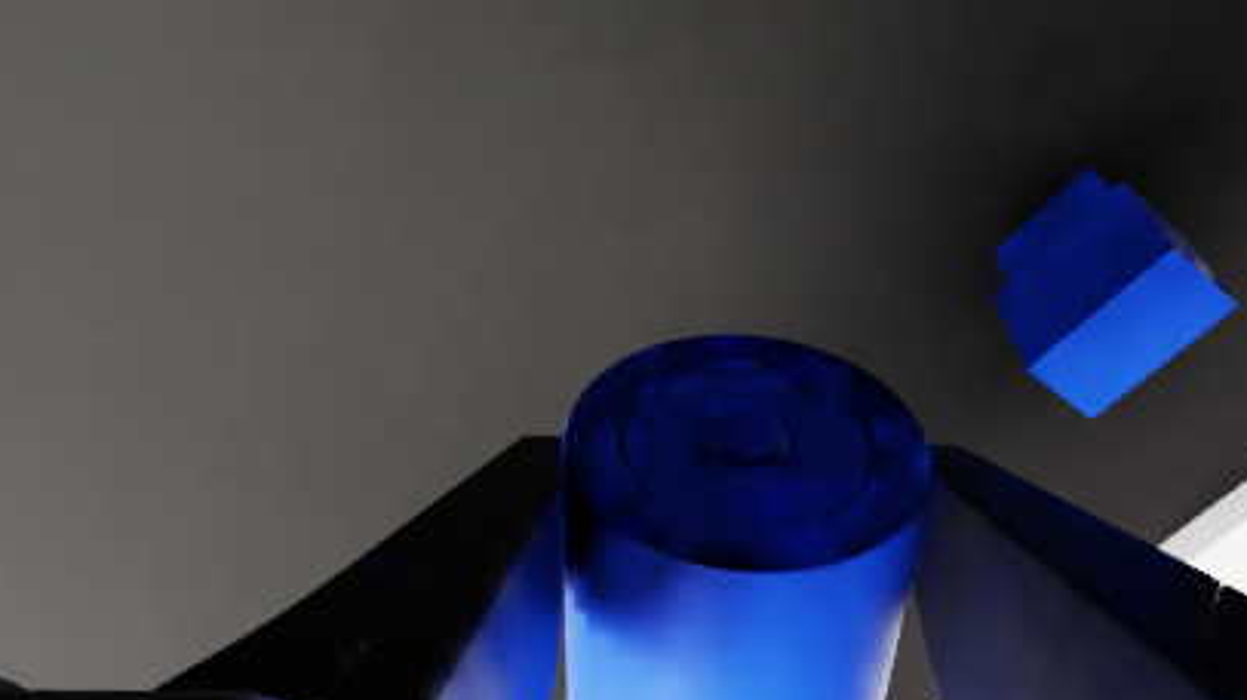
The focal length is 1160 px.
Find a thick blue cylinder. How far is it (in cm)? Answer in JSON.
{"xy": [704, 535], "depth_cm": 9.4}
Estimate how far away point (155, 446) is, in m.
0.173
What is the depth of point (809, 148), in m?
0.147
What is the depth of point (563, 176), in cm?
14.9
